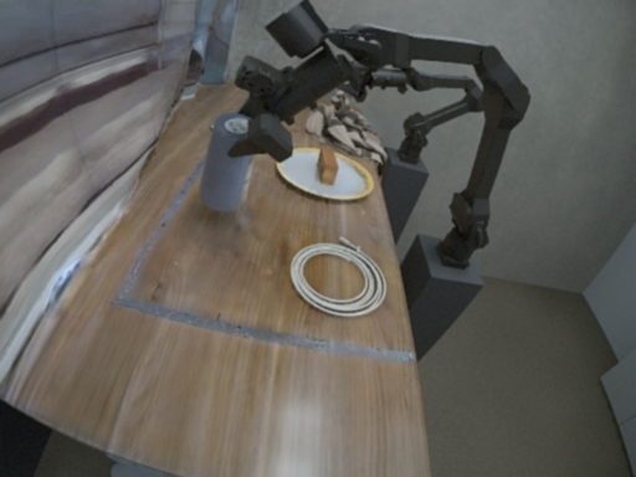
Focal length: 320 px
<question>From the camera, how far is the white coiled cord near column 297, row 283? Answer in inches. Return JSON.</question>
<answer>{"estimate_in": 20.6}</answer>
<question>From where this photo was taken, how far away is the point at column 175, row 177? Answer in inches. Return JSON.</question>
<answer>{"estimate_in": 26.8}</answer>
<question>How much depth separates the point at column 398, row 444 from the orange brick block near column 326, row 157? Answer in inches. Return JSON.</question>
<answer>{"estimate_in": 17.4}</answer>
<question>In three-dimensional space, how far apart are the white coiled cord near column 297, row 283 and the point at column 436, row 114? Answer in inches. Return JSON.</question>
<answer>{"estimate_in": 30.3}</answer>
<question>what is distance between the orange brick block near column 326, row 157 and the point at column 398, row 444
Answer in inches. Return JSON.</question>
<answer>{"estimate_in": 25.7}</answer>
